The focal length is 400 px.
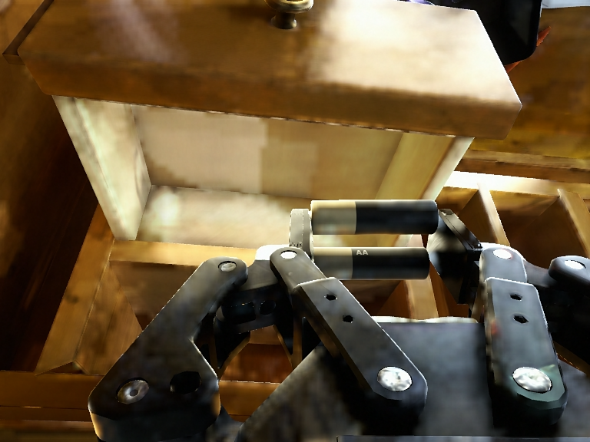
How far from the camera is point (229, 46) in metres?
0.17

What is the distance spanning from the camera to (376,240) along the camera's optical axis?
11.82 inches

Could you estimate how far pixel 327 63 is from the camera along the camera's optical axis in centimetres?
16.9

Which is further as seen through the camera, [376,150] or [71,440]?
[376,150]

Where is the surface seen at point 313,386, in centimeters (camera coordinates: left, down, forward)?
(-0.4, 3.3, 8.0)

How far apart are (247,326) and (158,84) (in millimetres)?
103

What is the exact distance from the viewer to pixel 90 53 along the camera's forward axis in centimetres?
15.4

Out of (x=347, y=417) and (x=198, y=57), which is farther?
(x=198, y=57)

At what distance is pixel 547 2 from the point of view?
1.180ft

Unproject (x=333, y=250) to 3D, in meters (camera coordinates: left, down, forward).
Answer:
(-0.016, 0.012, 0.167)

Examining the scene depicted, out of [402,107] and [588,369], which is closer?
[588,369]

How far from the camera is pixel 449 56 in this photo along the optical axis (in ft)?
0.60

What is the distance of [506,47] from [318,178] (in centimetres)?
21.7

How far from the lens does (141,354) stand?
0.09 m

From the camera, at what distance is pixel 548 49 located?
40.1 cm

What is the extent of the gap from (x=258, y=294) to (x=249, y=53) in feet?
0.34

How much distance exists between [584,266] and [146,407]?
0.400 feet
